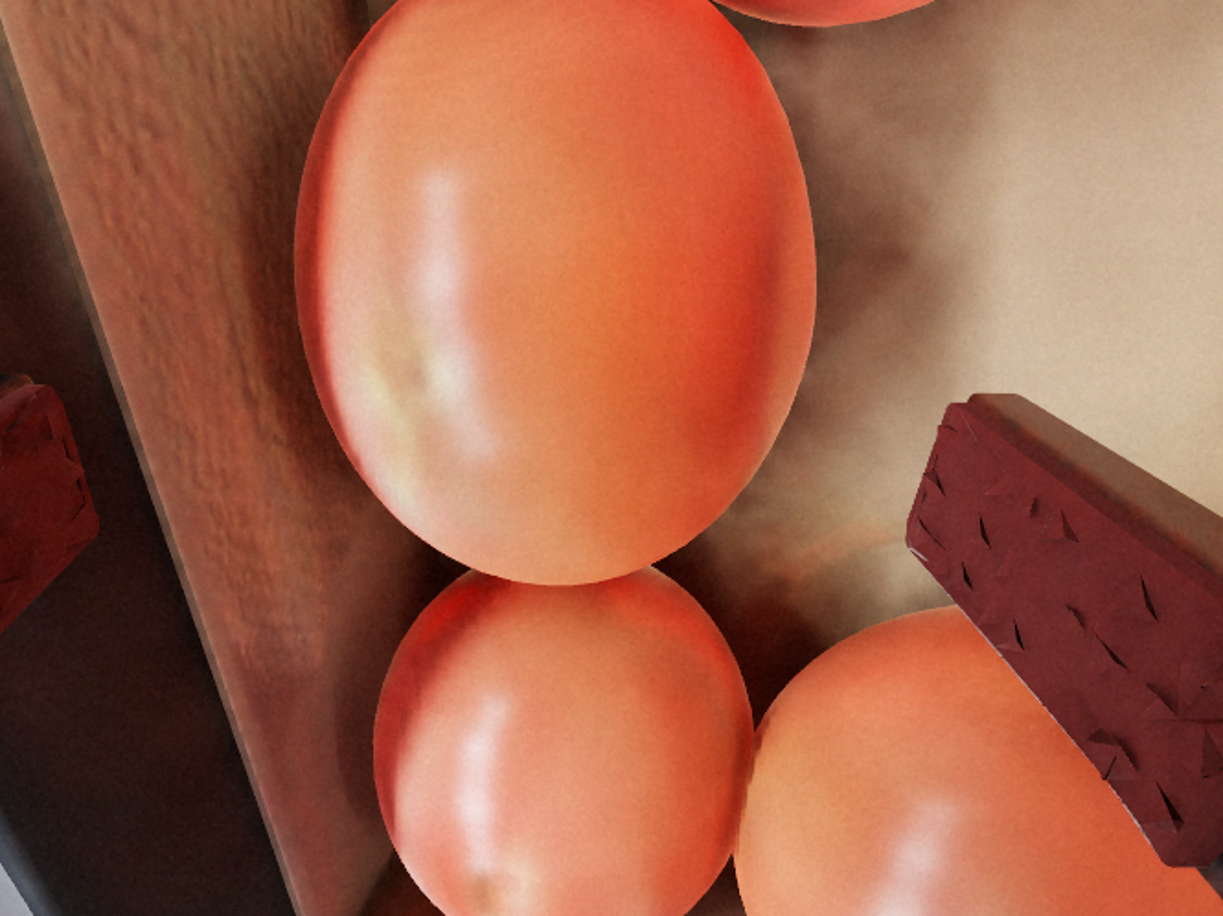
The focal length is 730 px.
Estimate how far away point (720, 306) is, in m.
0.09
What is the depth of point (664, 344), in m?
0.09
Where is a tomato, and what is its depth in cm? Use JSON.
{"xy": [569, 806], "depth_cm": 12.9}
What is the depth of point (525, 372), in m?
0.09
